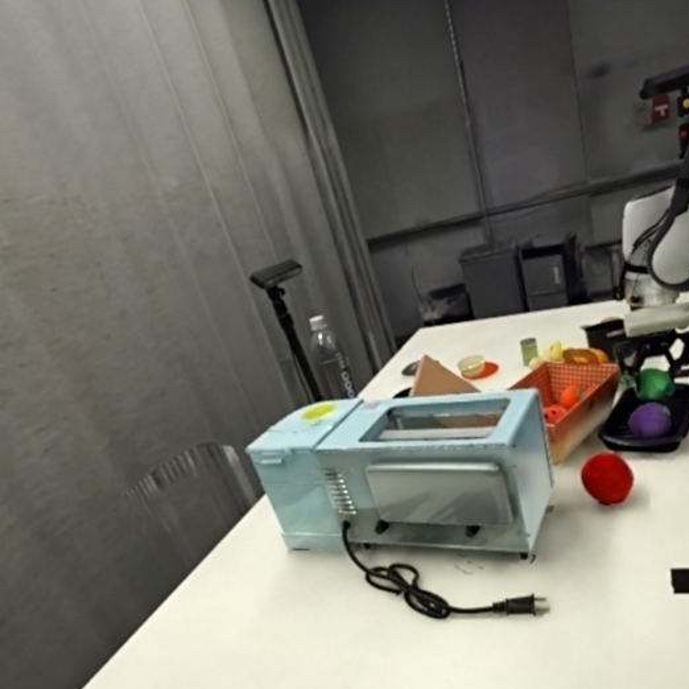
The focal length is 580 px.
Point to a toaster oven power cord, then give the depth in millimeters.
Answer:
(436, 613), 732 millimeters

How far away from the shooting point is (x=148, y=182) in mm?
1824

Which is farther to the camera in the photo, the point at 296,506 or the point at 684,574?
the point at 296,506

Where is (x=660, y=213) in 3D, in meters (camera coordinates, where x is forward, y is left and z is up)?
(0.906, -0.499, 0.199)

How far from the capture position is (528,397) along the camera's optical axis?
83.2 cm

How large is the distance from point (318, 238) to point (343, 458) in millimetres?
2022

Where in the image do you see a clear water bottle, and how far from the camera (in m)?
(330,347), 1.323 m

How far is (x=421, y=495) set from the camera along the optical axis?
793 mm

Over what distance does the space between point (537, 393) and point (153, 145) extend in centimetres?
150.6

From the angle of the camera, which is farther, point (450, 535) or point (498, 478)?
point (450, 535)

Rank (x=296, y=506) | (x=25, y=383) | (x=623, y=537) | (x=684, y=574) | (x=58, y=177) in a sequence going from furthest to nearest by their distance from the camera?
(x=58, y=177) → (x=25, y=383) → (x=296, y=506) → (x=623, y=537) → (x=684, y=574)

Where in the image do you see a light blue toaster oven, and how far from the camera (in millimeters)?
(475, 471), 736 millimeters

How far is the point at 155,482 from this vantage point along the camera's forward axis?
1576 mm

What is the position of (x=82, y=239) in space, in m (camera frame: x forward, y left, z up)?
(1.542, 0.598, 0.221)

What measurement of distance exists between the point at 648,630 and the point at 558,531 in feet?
0.764

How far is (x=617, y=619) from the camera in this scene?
631 mm

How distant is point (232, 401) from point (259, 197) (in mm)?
886

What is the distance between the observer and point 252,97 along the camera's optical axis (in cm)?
247.2

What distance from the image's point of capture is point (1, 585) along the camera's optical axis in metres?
1.126

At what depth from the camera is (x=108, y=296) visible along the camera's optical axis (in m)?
1.565

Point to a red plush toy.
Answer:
(613, 485)
